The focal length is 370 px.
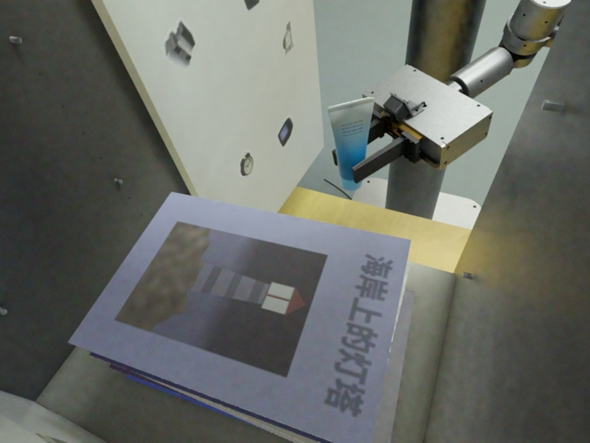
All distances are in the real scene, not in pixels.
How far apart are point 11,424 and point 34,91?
0.25 meters

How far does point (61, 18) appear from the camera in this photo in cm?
31.9

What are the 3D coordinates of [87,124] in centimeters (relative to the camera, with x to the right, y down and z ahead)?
(-20.4, -9.5, 36.7)

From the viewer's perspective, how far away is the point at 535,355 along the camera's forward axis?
0.12 metres

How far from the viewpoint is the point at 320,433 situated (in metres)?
0.25

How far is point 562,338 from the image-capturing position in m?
0.11

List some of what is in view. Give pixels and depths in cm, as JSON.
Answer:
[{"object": "blue white cream tube", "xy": [350, 130], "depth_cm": 43.7}, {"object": "lavender book", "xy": [197, 280], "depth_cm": 33.0}, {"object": "white book", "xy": [295, 436], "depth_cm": 27.7}]

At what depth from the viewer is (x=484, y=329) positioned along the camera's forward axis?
0.682 feet

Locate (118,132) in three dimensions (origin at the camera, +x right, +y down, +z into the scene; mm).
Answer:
(-190, -96, 404)

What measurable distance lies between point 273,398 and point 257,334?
4.9cm

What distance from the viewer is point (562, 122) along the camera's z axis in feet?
0.53

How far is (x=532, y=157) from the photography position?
7.92 inches

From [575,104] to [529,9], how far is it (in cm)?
40.8

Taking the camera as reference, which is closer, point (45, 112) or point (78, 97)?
point (45, 112)

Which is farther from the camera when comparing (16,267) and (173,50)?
(173,50)

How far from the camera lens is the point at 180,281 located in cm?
33.1

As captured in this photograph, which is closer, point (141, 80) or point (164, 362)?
point (164, 362)

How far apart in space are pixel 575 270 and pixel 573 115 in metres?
0.08
